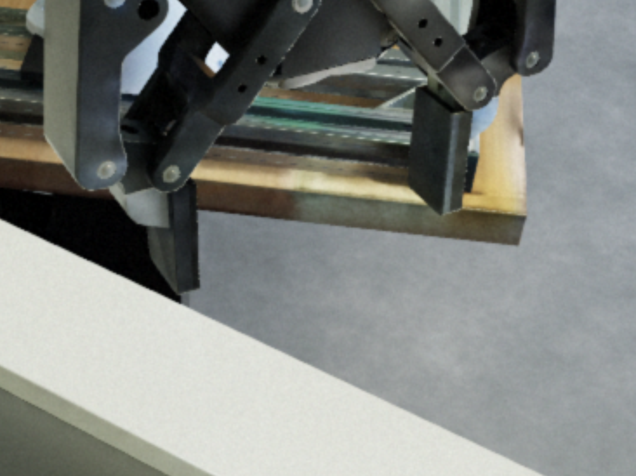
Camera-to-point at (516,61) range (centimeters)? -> Roughly 37.4 centimetres.
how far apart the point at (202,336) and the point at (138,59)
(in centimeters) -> I get 31.9 centimetres.
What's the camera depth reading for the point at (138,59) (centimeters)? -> The depth is 90.6 centimetres.
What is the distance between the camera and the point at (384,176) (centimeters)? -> Approximately 93.7 centimetres.
